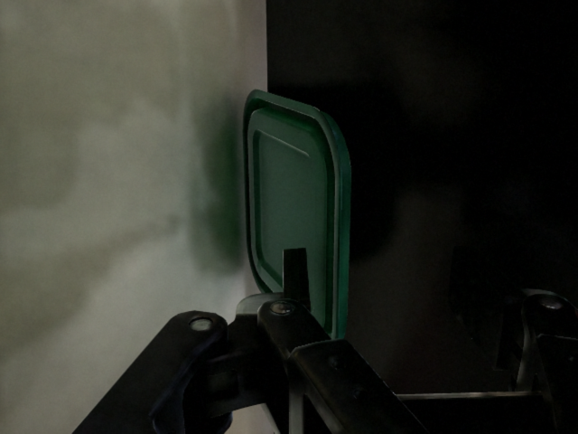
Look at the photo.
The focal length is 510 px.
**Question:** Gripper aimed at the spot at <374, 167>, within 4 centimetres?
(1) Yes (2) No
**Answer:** (1)

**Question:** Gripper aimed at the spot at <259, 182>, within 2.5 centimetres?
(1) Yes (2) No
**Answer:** (2)

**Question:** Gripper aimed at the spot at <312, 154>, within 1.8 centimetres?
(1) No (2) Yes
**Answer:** (1)

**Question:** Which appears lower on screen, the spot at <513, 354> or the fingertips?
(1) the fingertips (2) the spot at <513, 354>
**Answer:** (2)

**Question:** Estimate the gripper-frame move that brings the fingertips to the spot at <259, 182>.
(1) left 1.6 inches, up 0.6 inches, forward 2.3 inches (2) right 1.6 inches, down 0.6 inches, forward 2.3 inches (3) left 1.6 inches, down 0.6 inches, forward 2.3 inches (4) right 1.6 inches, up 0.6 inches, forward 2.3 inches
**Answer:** (1)

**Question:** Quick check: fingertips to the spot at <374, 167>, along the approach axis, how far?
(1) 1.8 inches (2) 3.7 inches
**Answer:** (1)

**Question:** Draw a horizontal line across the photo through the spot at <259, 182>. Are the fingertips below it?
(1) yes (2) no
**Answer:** (1)

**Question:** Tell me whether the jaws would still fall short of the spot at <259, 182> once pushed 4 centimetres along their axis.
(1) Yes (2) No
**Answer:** (1)

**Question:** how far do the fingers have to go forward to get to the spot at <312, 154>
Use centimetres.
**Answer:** 0.7 centimetres.

